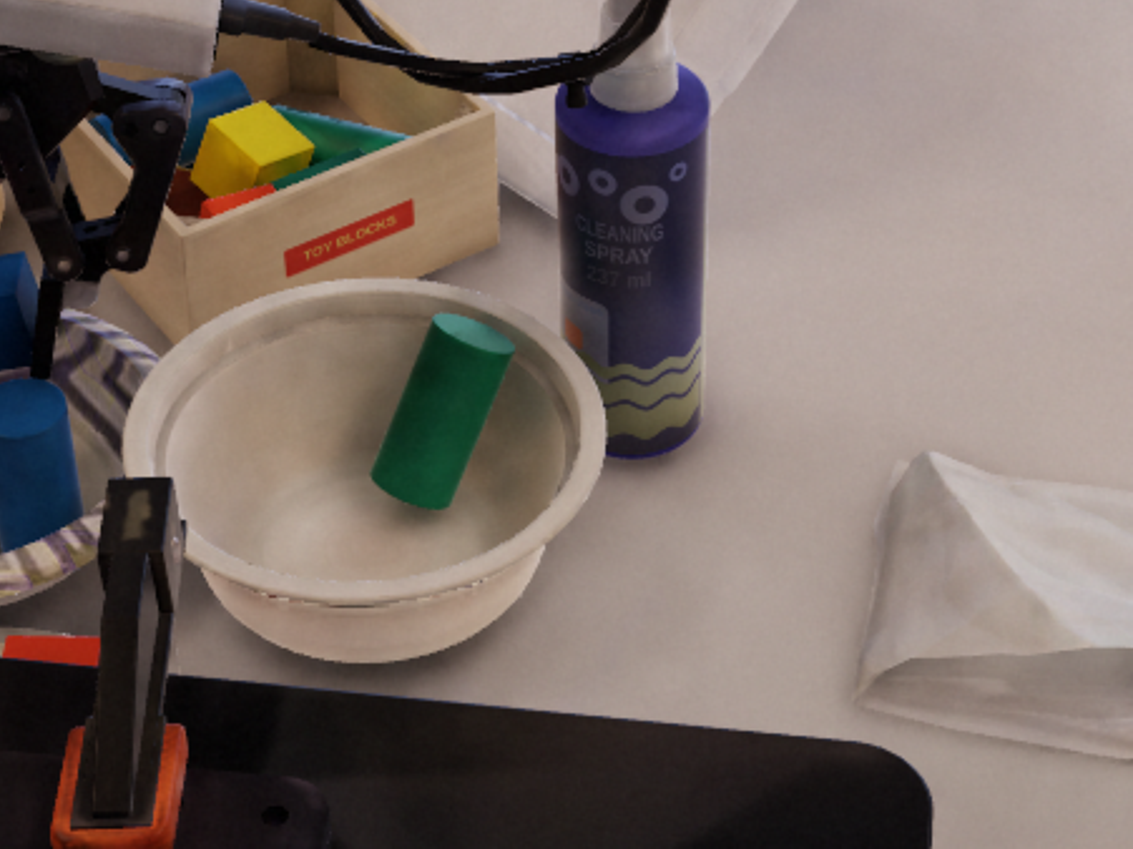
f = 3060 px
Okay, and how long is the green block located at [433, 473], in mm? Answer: Roughly 65 millimeters
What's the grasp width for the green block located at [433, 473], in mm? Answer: Roughly 29 millimeters
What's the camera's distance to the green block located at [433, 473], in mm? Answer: Roughly 1011 millimeters
